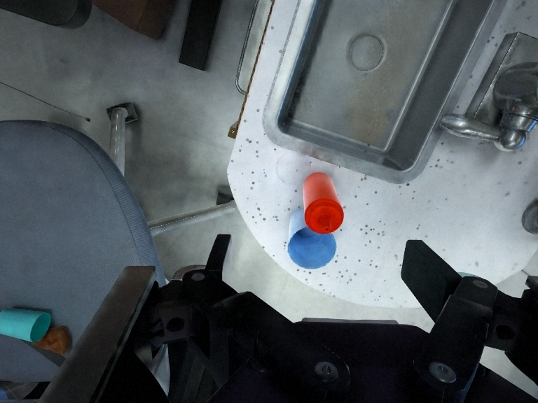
Is it the point at x=420, y=36 or the red sauce bottle at x=320, y=185 that's closer to the gripper fingers? Return JSON. -> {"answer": "red sauce bottle at x=320, y=185"}
In image terms, is the faucet handle at x=506, y=143 left of the end effector? Return JSON. -> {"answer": false}
can u tell if the point at x=333, y=84 is left or right of gripper
Return JSON. -> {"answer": "right"}
